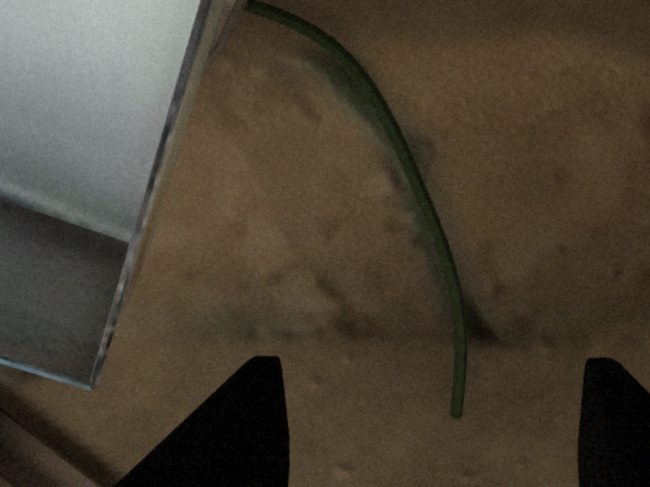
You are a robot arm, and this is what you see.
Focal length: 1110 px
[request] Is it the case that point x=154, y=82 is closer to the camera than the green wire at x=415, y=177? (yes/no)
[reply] yes
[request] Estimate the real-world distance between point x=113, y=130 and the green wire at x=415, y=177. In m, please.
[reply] Estimated: 0.104 m.
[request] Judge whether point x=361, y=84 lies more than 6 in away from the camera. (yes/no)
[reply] yes
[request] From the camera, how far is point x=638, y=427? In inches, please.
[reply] The camera is 3.6 in from point x=638, y=427.
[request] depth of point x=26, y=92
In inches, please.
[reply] It's about 9.6 in away.
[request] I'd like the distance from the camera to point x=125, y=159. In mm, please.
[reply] 251 mm.
